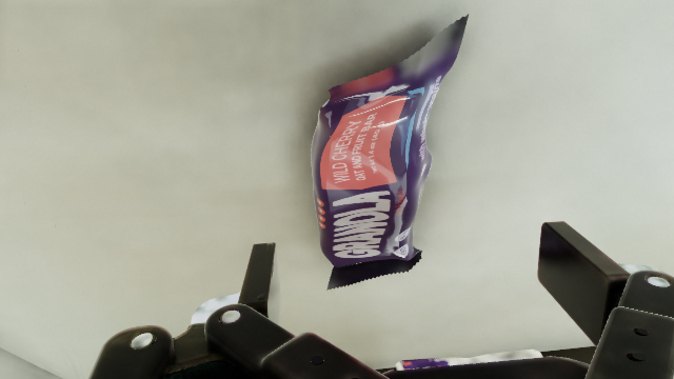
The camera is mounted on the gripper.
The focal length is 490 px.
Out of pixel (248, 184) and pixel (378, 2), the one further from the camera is pixel (248, 184).
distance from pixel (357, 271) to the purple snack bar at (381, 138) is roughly 10 cm
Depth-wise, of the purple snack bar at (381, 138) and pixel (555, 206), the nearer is the purple snack bar at (381, 138).
